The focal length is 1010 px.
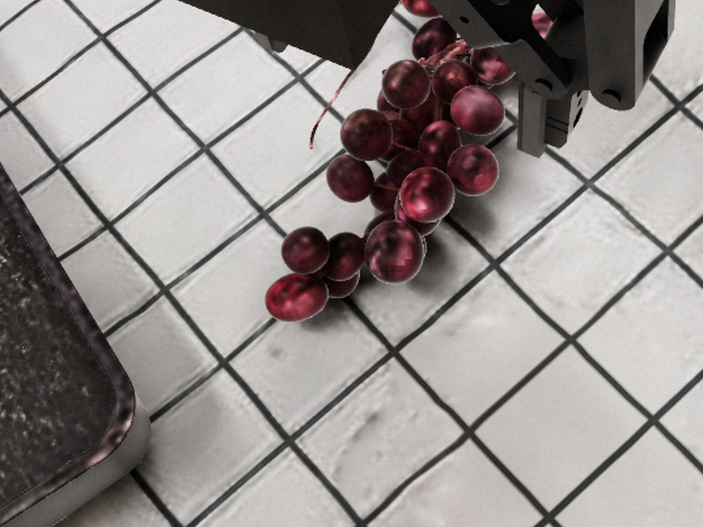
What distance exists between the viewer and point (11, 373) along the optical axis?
14.49 inches

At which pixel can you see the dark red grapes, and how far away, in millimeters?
(416, 171), 337 millimeters

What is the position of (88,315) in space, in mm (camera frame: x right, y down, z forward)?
(-88, 17, 336)

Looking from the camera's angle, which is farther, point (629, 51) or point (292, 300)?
point (292, 300)

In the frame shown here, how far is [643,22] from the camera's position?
226mm

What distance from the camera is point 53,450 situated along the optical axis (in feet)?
1.159

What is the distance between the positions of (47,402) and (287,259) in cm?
10.3

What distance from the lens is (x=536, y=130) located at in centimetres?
28.4

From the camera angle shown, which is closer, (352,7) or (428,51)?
(352,7)

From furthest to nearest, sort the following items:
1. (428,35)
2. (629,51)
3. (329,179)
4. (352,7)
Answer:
(428,35) → (329,179) → (629,51) → (352,7)

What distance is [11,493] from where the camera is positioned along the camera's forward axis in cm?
34.9

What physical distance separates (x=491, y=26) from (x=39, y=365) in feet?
0.707

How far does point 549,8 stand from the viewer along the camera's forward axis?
26.4 cm

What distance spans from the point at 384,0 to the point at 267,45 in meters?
0.172

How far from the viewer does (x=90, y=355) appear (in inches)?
14.40

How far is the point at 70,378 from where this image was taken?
1.192ft

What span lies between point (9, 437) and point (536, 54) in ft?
0.752

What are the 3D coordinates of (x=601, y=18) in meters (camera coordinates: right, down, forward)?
(0.056, -0.055, 0.225)
